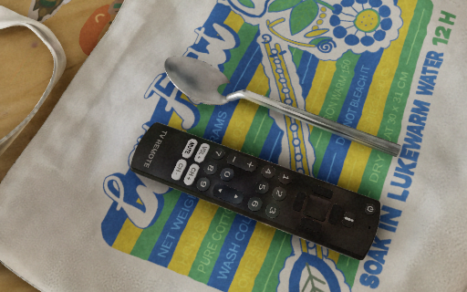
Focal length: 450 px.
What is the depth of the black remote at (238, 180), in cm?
27.3
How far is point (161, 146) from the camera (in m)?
0.29
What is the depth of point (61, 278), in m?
0.27
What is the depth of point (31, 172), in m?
0.29
